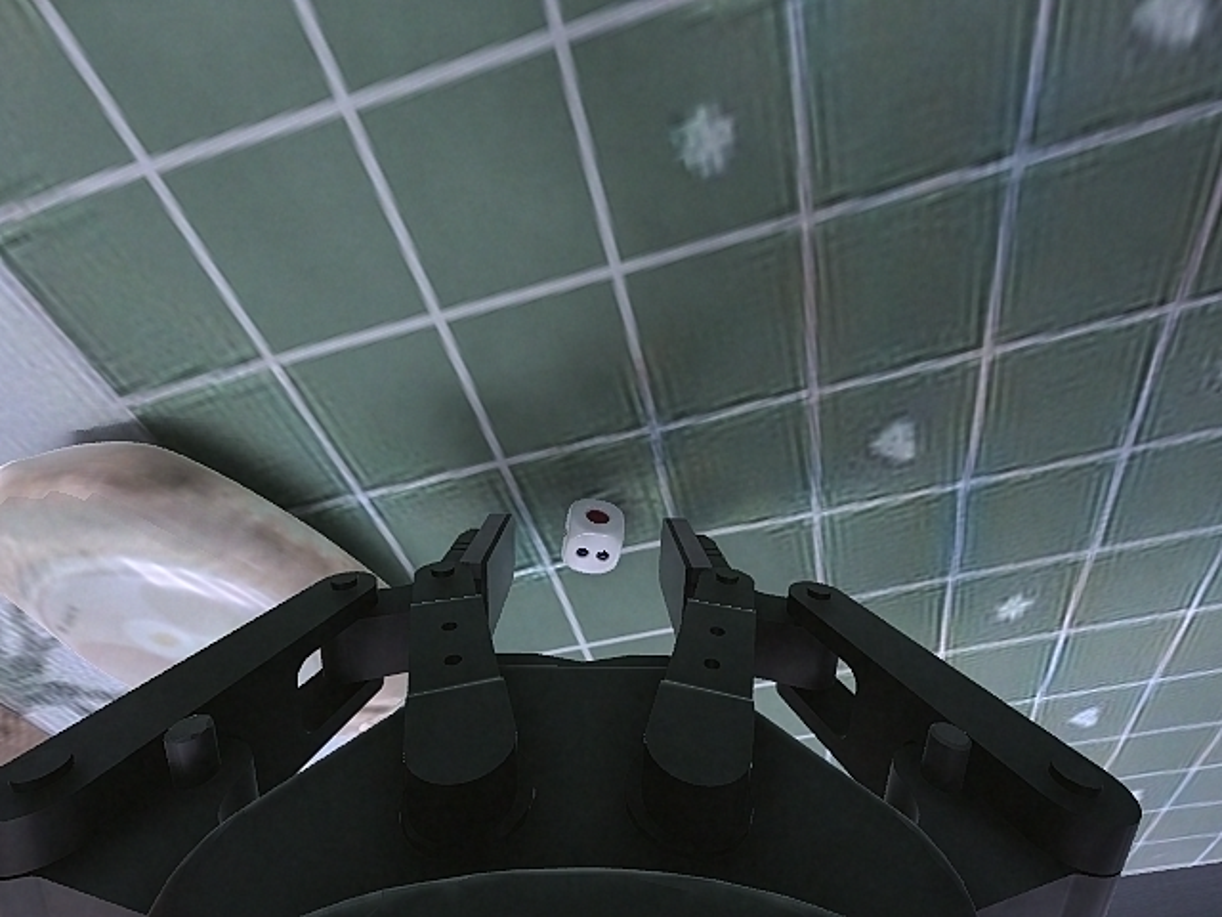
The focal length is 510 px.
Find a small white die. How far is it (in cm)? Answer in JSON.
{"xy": [596, 520], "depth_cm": 16.2}
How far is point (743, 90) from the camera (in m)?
0.110
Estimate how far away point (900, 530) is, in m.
0.179
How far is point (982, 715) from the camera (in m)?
0.073
